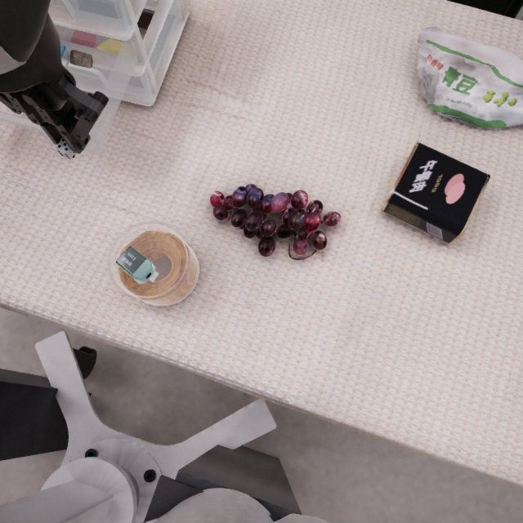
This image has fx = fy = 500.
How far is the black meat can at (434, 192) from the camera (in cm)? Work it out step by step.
Physical size ≈ 9.5 cm
Opposite edges: (398, 175), (474, 212)
Size in the image = √((474 - 398)² + (212 - 175)²) = 85 px
Depth = focal length × physical size / size in the image = 500 × 9.5 / 85 = 55.9 cm
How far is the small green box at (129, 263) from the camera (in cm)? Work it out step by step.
Physical size ≈ 2.4 cm
Opposite edges: (124, 271), (138, 252)
Size in the image = √((138 - 124)² + (271 - 252)²) = 24 px
Depth = focal length × physical size / size in the image = 500 × 2.4 / 24 = 50.0 cm
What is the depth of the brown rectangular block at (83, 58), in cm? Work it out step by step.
Physical size ≈ 2.8 cm
Opposite edges: (70, 56), (92, 61)
Size in the image = √((92 - 70)² + (61 - 56)²) = 23 px
Depth = focal length × physical size / size in the image = 500 × 2.8 / 23 = 60.9 cm
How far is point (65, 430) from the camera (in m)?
1.19
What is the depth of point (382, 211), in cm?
62.0
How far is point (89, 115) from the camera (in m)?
0.40
